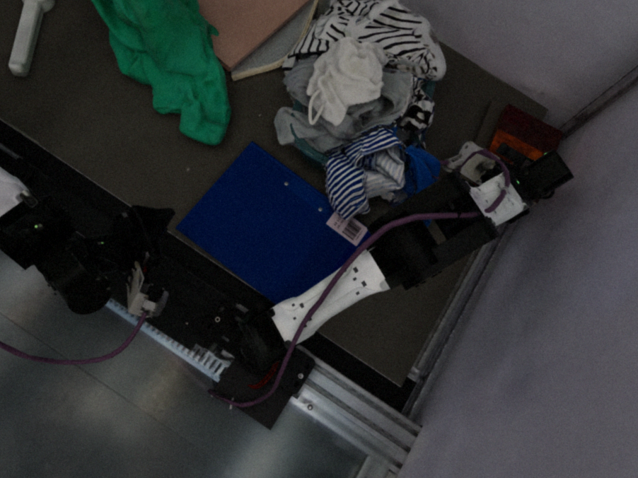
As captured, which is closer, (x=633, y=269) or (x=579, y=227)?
(x=633, y=269)

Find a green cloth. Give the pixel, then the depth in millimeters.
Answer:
(181, 54), 882 millimeters

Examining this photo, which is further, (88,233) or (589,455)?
(88,233)

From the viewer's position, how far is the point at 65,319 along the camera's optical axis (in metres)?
0.79

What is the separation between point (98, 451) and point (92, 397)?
8.4 centimetres

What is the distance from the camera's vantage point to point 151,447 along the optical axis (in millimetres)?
751

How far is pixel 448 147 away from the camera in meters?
1.02

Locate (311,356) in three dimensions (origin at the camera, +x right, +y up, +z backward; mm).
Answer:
(-14, -209, -839)

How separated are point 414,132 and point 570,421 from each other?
0.55 metres

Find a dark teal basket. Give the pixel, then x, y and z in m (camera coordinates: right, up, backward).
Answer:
(315, 158), at (-0.006, 0.145, -0.855)

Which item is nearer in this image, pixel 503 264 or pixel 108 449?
pixel 108 449

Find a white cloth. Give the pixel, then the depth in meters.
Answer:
[353,84], 0.818 meters

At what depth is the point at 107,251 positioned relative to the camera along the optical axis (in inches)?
26.17

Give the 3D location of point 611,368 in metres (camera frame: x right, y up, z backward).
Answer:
(0.300, -0.133, -0.490)

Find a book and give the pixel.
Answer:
[484, 127]

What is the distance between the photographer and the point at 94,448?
73.8 centimetres

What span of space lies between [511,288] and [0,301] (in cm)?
88.1

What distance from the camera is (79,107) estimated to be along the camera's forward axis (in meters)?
0.91

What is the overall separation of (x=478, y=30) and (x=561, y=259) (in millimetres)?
565

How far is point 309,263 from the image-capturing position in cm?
88.4

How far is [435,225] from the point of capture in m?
0.96
